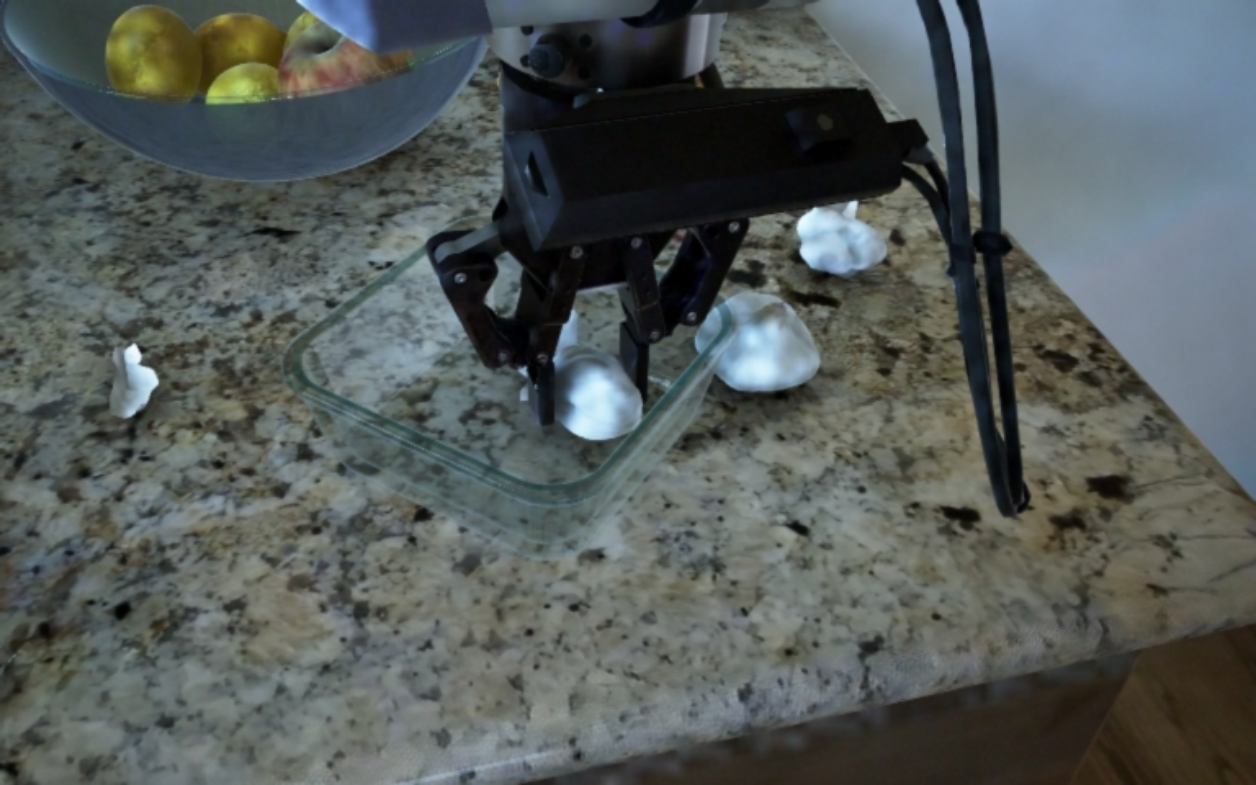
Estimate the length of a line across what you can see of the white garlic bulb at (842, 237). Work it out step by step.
Real size ≈ 3.9 cm
Edges: (807, 263), (864, 222)
Size in pixels = √((864 − 807)² + (263 − 222)²) = 70 px
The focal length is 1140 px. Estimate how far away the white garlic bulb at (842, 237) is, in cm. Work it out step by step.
Depth = focal length × real size / size in pixels = 1140 × 3.9 / 70 = 63.5 cm
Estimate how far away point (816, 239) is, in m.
0.65
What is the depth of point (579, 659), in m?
0.46
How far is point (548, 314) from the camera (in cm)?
48.1
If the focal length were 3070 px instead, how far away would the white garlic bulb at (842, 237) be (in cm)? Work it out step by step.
Depth = focal length × real size / size in pixels = 3070 × 3.9 / 70 = 171.0 cm
